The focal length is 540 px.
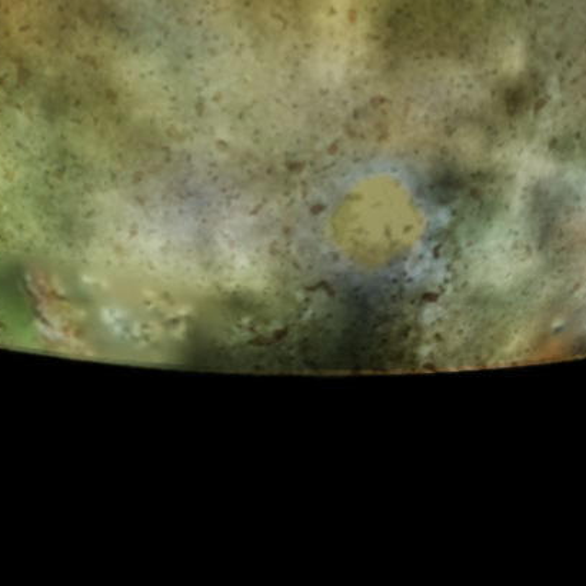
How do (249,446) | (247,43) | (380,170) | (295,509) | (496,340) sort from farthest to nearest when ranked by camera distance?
(295,509)
(249,446)
(496,340)
(380,170)
(247,43)

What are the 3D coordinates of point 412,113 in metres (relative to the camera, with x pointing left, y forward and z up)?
(-0.085, 0.346, 0.115)

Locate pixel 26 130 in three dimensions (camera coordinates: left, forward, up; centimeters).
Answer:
(18.5, 32.7, 11.0)

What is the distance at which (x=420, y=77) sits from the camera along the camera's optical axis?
0.334 m

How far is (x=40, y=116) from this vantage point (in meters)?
0.323

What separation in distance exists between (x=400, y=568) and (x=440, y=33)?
23.41 inches

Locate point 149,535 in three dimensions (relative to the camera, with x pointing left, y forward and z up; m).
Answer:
(0.140, 0.559, -0.281)

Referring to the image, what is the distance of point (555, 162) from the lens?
37.5 cm

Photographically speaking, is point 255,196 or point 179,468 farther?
point 179,468

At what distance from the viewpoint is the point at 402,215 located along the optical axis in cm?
38.3

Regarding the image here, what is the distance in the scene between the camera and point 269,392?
0.443 metres

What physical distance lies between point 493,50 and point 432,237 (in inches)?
5.50

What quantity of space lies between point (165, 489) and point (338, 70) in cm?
41.8

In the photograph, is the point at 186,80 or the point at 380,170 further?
the point at 380,170

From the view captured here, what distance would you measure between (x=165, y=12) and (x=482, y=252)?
11.48 inches

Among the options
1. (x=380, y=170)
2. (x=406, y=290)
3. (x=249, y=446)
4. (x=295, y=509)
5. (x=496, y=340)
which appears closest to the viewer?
(x=380, y=170)

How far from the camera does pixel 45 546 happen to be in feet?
1.910

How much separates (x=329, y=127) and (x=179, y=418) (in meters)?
0.276

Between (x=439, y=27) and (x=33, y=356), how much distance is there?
0.403m

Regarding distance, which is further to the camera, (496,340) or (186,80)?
(496,340)

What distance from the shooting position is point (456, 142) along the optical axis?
359 mm

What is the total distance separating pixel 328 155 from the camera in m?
0.355

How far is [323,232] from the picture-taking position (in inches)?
15.13
